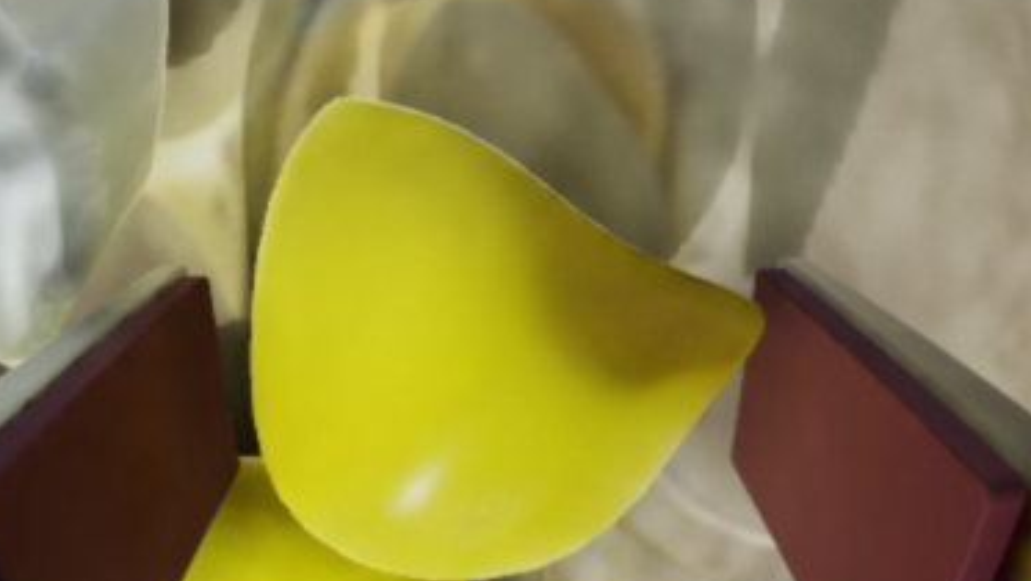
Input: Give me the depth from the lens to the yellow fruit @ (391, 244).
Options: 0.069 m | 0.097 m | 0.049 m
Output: 0.049 m
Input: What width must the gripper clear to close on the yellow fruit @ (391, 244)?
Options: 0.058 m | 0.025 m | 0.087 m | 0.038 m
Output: 0.038 m
